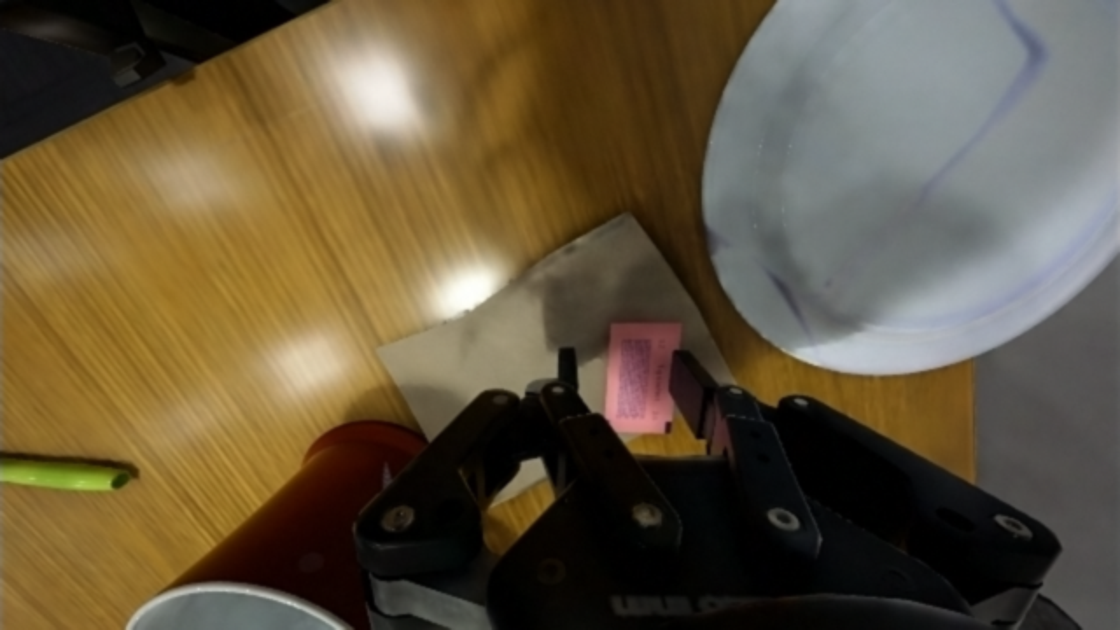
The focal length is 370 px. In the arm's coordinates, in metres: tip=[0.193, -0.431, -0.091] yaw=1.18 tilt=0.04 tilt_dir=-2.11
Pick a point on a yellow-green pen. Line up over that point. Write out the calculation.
Yellow-green pen: at (13, 471)
Where the gripper would land: (618, 357)
Gap right in the image ≈ -0.333 m
Gap up in the image ≈ -0.080 m
Image right, in the arm's axes = (cos(yaw), sin(yaw)) = (cos(1.18), sin(1.18)) = (0.381, 0.925)
Image up, in the arm's axes = (-sin(yaw), cos(yaw)) = (-0.925, 0.381)
Move = gap right × image right + gap up × image up = -0.333 × (0.381, 0.925) + (-0.080) × (-0.925, 0.381) = (-0.053, -0.339) m
Goal = tip + move = (0.193, -0.431) + (-0.053, -0.339) = (0.140, -0.770) m
Distance to move = √((-0.053)² + (-0.339)²) = 0.343 m
Lined up to begin with (within 0.02 m)? 0.343 ≥ 0.02, so no
